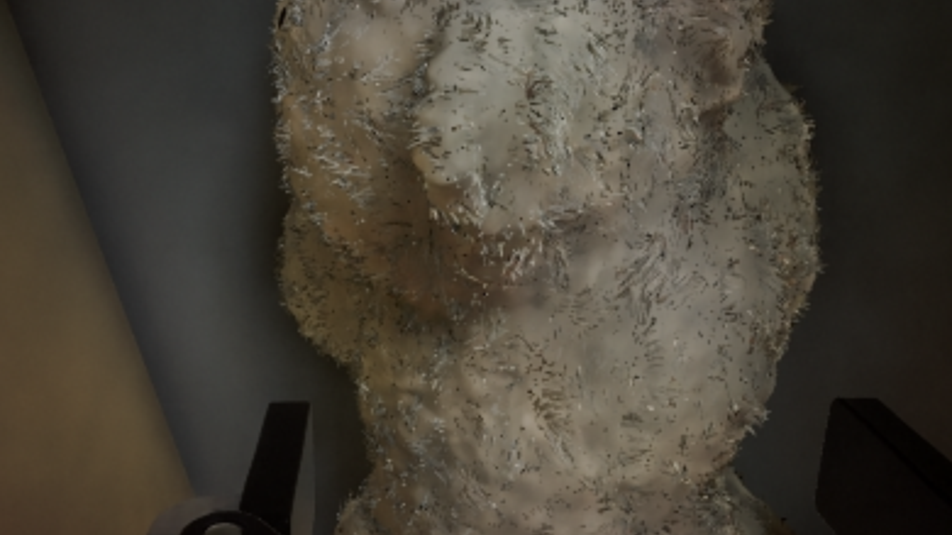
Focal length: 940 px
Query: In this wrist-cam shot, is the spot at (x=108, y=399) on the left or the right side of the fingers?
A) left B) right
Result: A)
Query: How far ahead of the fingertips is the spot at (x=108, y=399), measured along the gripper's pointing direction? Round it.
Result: 2 centimeters
